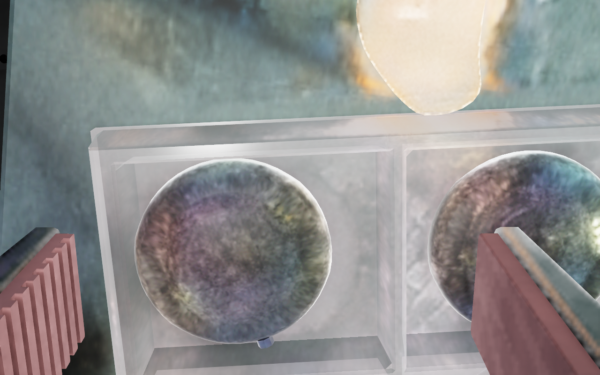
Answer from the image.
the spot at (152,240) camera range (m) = 0.156
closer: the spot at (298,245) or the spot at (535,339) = spot at (535,339)
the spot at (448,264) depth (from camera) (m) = 0.161
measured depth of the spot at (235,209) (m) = 0.153
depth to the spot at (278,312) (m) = 0.162
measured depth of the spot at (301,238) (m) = 0.157
